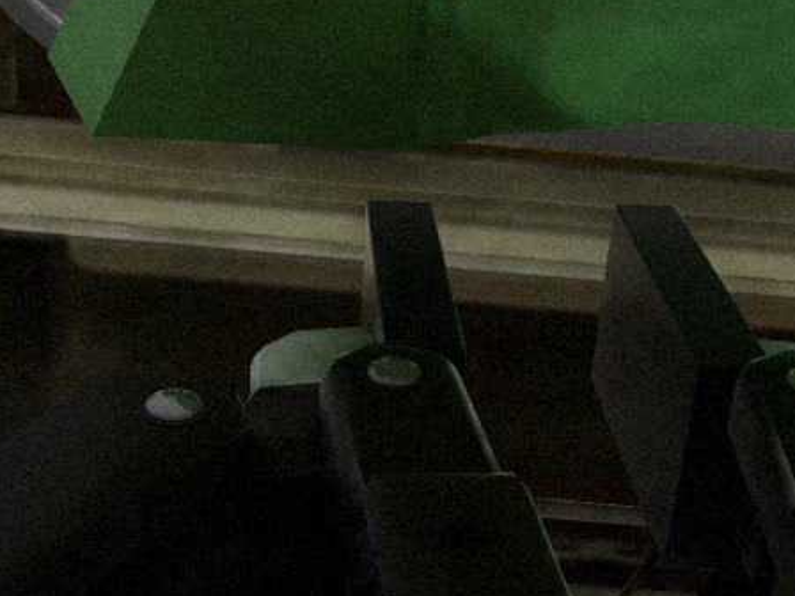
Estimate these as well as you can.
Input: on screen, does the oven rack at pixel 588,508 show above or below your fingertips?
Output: In the picture, the oven rack at pixel 588,508 is below the fingertips.
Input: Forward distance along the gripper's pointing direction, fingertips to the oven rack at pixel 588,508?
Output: 1.0in ahead.
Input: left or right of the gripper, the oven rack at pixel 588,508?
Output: Looks like right.
